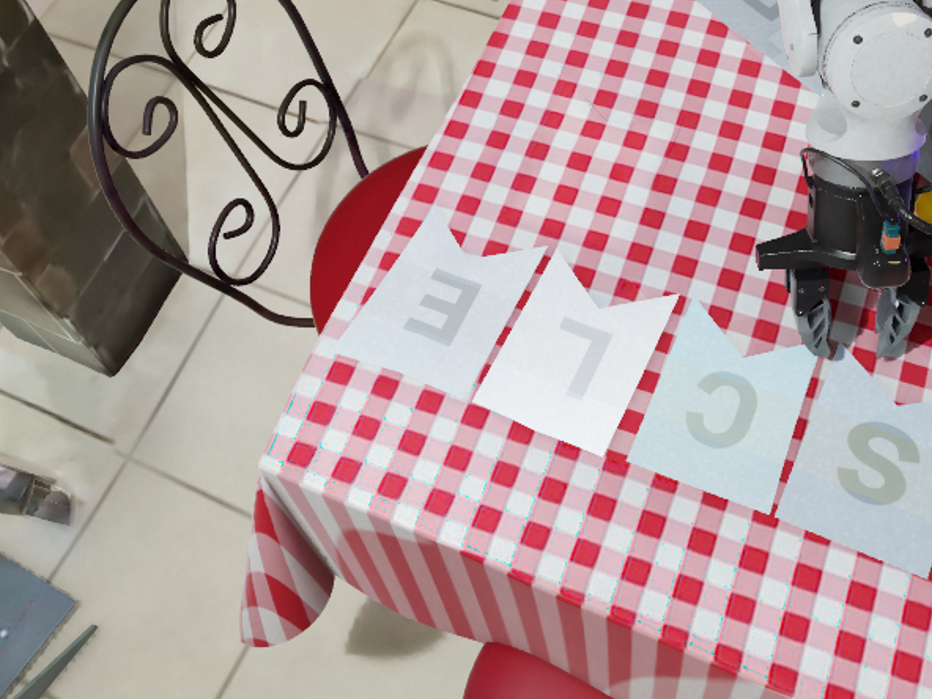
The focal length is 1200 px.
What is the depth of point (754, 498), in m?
0.912
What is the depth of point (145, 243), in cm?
122.3
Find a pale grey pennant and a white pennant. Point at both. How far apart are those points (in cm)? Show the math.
Pale grey pennant: at (449, 317), depth ≈ 101.1 cm
White pennant: at (584, 351), depth ≈ 98.5 cm
Gap in the image plane ≈ 11.6 cm
Depth gap = 101.1 − 98.5 = 2.6 cm
Straight-line distance = √(gap in the image plane² + depth gap²) = √(11.6² + 2.6²) = 11.9 cm
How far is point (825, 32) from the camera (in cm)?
78.9
